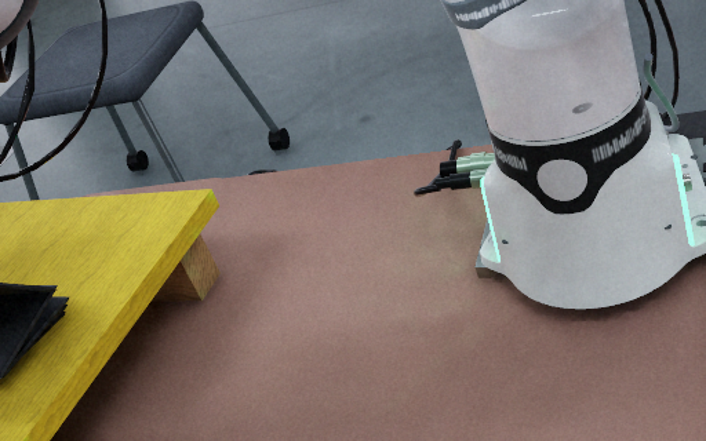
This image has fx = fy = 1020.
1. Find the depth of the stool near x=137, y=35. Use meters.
Roughly 2.461 metres
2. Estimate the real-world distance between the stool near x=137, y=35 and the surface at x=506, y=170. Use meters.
Roughly 1.884 metres
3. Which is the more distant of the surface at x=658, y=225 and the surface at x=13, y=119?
The surface at x=13, y=119
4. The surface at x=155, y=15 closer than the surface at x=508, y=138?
No
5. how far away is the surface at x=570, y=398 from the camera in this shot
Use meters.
Roughly 0.709 metres
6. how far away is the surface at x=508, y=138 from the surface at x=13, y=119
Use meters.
Roughly 1.921 metres
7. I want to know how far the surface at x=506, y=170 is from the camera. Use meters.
Roughly 0.735 metres
